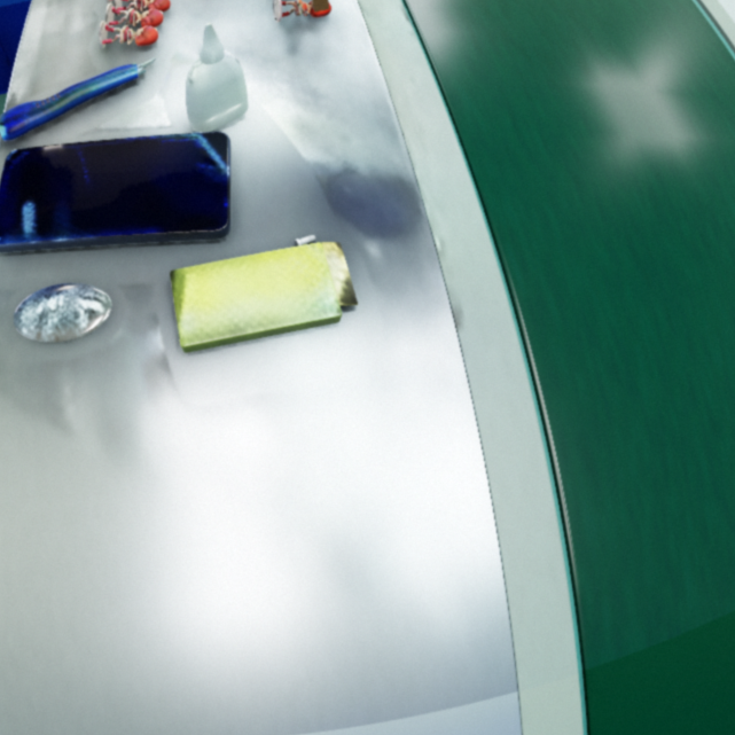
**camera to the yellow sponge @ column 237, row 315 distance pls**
35.5 centimeters

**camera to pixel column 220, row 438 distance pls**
34.3 centimeters

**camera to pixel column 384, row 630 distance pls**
32.2 centimeters

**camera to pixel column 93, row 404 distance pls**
33.6 centimeters

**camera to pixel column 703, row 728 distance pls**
32.7 centimeters

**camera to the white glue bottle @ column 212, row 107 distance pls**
38.5 centimeters

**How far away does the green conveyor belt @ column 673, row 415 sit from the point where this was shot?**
39.6 centimeters

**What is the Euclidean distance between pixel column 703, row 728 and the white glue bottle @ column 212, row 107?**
56.6 centimeters

